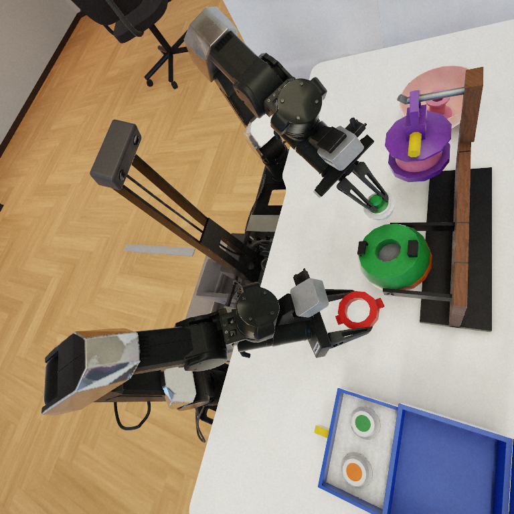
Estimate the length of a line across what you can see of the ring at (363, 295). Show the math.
True size ≈ 6.5 cm
Edge pixels: (339, 304), (378, 317)
Apparent size = √((378 - 339)² + (317 - 304)²) = 41 px
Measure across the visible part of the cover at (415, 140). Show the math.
True size ≈ 10.1 cm
Edge pixels: (404, 161), (432, 111)
Apparent size = √((432 - 404)² + (161 - 111)²) = 57 px
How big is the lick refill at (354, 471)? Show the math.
True size ≈ 4.7 cm
Edge pixels: (343, 477), (370, 463)
Apparent size = √((370 - 343)² + (477 - 463)²) = 30 px
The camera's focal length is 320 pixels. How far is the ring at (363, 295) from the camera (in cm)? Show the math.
Distance = focal length × true size / apparent size = 320 × 6.5 / 41 = 50.7 cm
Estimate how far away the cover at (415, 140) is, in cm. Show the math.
Distance = focal length × true size / apparent size = 320 × 10.1 / 57 = 56.7 cm
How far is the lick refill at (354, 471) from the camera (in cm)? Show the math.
Distance = focal length × true size / apparent size = 320 × 4.7 / 30 = 50.1 cm
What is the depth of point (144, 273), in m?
2.01
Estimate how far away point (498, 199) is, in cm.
60.4
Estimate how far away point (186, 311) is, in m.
1.75
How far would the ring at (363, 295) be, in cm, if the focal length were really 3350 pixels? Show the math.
Distance = focal length × true size / apparent size = 3350 × 6.5 / 41 = 531.1 cm
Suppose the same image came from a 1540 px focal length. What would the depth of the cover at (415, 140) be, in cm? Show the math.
Distance = focal length × true size / apparent size = 1540 × 10.1 / 57 = 272.9 cm
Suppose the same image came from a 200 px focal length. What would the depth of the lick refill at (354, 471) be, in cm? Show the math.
Distance = focal length × true size / apparent size = 200 × 4.7 / 30 = 31.3 cm
